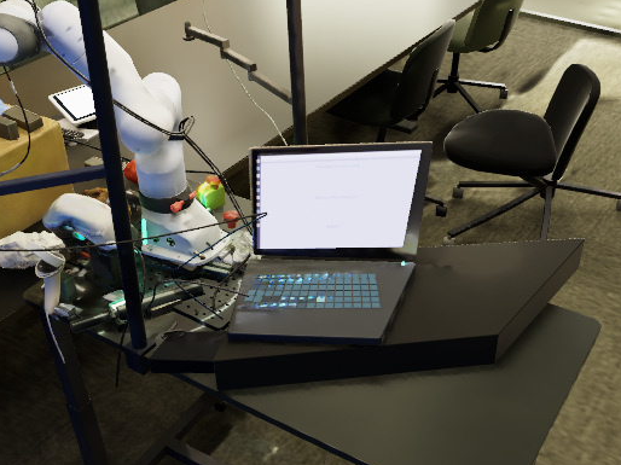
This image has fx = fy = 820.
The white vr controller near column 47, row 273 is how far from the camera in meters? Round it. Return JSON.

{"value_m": 1.8}

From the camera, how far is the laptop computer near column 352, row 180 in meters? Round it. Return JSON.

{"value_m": 1.7}

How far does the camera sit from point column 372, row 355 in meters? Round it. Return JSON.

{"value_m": 1.7}

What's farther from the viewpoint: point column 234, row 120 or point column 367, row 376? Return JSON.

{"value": "point column 234, row 120"}

